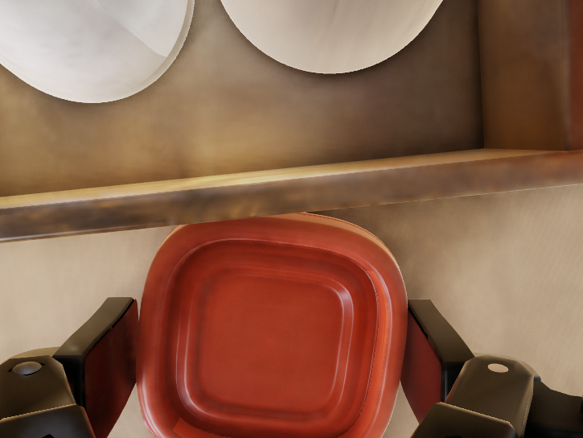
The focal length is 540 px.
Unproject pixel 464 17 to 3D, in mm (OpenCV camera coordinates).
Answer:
(46, -54, 145)

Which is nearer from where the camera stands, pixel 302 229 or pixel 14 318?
pixel 302 229

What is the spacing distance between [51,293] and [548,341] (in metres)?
0.15

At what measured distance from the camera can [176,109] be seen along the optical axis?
0.480ft

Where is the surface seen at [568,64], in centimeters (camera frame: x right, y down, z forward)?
(5.4, -3.0, 10.6)

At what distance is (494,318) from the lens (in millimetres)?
167

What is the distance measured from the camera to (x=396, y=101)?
14.8 centimetres

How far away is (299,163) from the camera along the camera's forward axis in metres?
0.15

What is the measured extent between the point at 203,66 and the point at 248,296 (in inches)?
2.46

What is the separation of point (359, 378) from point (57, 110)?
10.7cm

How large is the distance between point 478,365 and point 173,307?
0.07 meters

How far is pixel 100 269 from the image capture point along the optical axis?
0.16m

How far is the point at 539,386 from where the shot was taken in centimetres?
9.9

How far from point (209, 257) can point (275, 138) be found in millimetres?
38

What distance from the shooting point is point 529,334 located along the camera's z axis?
0.552 feet

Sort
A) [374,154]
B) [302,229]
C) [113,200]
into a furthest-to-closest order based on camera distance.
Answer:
[374,154], [302,229], [113,200]

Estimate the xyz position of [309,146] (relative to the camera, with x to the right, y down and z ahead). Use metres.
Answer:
(0.005, -0.020, 0.149)

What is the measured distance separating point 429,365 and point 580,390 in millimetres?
90

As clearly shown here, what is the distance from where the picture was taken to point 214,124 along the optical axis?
14.7 centimetres

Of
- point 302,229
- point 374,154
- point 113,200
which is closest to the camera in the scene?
point 113,200

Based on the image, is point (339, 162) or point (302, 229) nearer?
point (302, 229)

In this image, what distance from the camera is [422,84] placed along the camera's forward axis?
0.15 m
